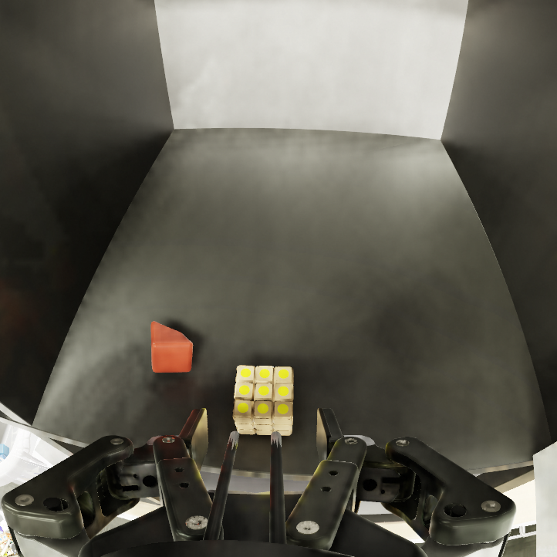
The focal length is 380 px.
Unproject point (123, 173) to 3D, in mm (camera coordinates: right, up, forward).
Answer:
(-143, 95, 323)

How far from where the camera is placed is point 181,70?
38.5 cm

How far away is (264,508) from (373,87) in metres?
0.421

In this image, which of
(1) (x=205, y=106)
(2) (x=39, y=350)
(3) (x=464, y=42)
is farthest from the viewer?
(1) (x=205, y=106)

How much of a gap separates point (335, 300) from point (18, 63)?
0.260m

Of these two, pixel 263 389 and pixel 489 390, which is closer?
pixel 263 389

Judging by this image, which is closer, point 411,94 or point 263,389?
point 263,389

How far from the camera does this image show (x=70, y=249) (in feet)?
0.817

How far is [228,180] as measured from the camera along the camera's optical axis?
36.7cm

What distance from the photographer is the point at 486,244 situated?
306 mm

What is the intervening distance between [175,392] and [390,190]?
0.875 feet

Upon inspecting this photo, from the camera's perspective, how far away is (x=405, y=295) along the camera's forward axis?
27.2 centimetres

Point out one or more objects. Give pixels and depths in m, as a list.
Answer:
- puzzle cube (264,387): 0.194 m

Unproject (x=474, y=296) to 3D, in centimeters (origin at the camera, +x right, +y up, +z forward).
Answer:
(15.2, -1.6, 26.9)

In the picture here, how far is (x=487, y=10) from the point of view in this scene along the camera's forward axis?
25.8 centimetres

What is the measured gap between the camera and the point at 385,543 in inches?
2.92

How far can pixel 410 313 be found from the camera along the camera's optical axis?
261 millimetres

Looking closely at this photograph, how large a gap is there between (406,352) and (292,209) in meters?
0.164
